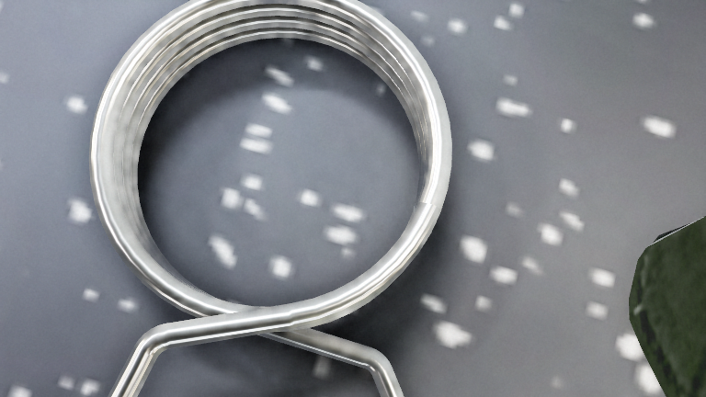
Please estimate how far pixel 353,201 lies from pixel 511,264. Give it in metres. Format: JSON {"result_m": 0.031}
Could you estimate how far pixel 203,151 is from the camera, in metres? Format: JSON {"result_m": 0.121}
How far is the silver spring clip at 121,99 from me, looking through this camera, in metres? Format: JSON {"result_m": 0.106}
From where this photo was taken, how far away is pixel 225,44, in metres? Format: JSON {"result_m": 0.122}
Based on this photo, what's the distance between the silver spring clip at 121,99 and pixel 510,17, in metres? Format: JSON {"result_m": 0.074}
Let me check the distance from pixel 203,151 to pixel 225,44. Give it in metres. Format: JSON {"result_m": 0.020}
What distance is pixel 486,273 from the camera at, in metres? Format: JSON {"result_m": 0.118}
